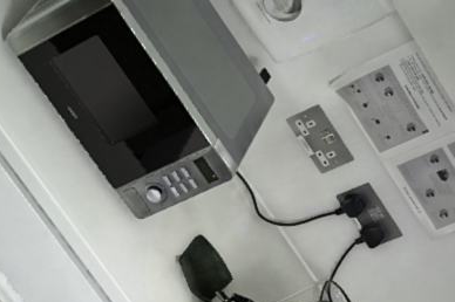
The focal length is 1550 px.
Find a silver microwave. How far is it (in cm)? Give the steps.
Location: (172, 118)
Endpoints: (73, 134), (224, 24)
Size in pixels = √((224 - 73)² + (134 - 24)²) = 187 px
Real size ≈ 37.0 cm
Depth = focal length × real size / size in pixels = 1550 × 37.0 / 187 = 306.7 cm
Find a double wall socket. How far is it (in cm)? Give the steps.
Location: (312, 138)
Endpoints: (301, 111), (338, 167)
Size in pixels = √((338 - 301)² + (167 - 111)²) = 67 px
Real size ≈ 14.6 cm
Depth = focal length × real size / size in pixels = 1550 × 14.6 / 67 = 337.8 cm
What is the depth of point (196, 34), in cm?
290.8
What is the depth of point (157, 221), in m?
3.073
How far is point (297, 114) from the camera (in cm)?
323.5
